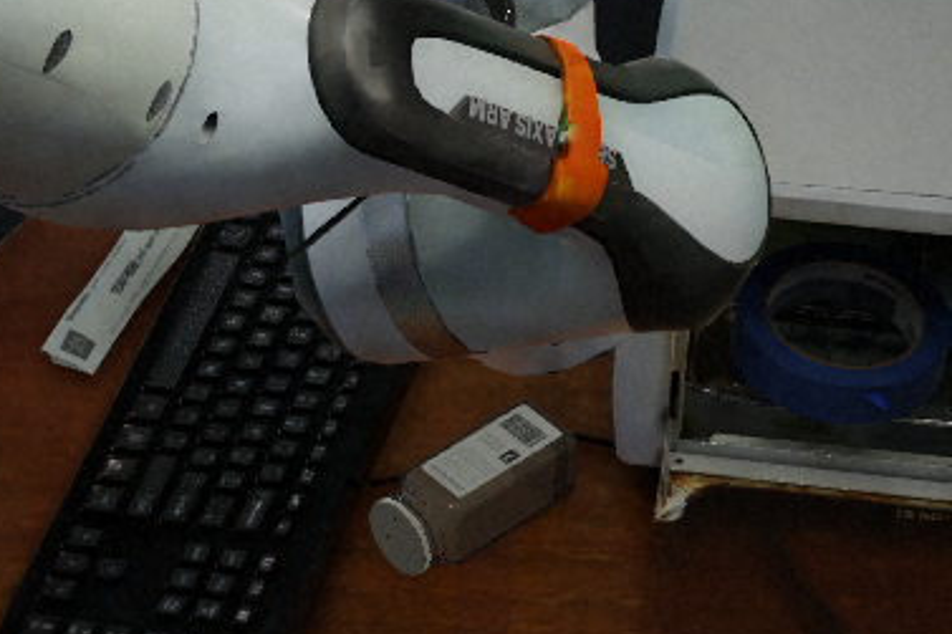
the small pepper shaker distance from viewpoint	2.3 metres.
the black keyboard at pixel (x=114, y=615) / the small pepper shaker at pixel (x=493, y=466) distance	0.2 metres.
physical length of the small pepper shaker	0.1 metres.
the black keyboard at pixel (x=114, y=615) depth from viewpoint	2.3 metres.
